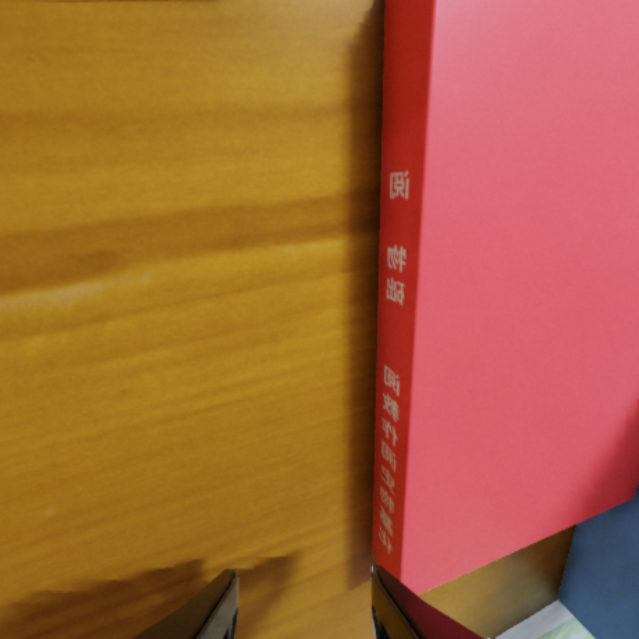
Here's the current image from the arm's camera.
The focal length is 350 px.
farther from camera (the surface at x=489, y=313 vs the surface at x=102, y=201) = the surface at x=489, y=313
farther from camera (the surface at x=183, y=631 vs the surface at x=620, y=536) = the surface at x=620, y=536
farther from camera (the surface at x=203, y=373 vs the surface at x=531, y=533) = the surface at x=531, y=533
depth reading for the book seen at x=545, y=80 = 4.1 inches
